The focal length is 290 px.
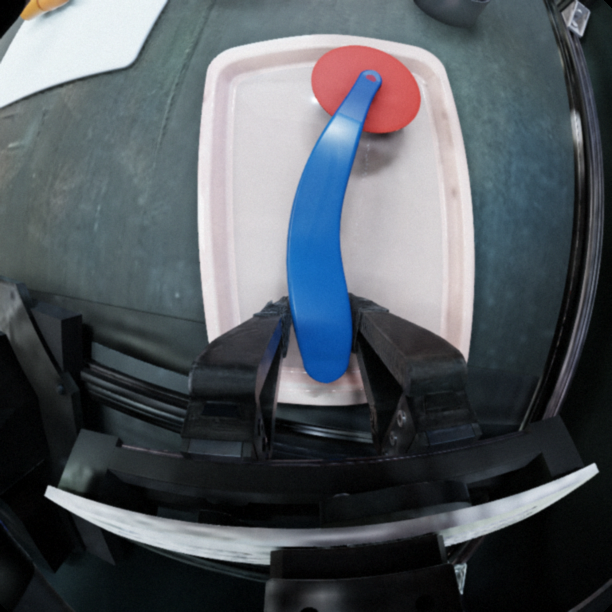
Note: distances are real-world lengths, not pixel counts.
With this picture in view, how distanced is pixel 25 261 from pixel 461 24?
1.299 ft

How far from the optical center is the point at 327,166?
0.12m

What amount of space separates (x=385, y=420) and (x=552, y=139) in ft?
0.77

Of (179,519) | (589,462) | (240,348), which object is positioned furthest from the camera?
(179,519)

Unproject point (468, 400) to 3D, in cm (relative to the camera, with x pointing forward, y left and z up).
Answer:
(7.3, -4.7, -2.7)

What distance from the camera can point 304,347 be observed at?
12.7cm

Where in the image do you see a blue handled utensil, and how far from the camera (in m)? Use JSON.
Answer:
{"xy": [352, 76], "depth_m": 0.117}

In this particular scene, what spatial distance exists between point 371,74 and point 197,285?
15.1 cm

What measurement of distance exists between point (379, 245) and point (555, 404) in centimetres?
18.3

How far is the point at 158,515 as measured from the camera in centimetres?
19.7

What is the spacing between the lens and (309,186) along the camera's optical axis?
0.381 ft

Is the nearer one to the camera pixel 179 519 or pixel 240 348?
pixel 240 348

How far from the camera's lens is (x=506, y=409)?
0.17 m

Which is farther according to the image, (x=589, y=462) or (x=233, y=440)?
(x=589, y=462)

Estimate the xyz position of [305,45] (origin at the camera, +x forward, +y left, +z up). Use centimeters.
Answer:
(13.0, 0.0, 15.8)

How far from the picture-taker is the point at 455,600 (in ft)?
0.07

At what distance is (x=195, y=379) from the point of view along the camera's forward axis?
75 mm

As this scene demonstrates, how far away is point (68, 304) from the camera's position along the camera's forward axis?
0.556ft
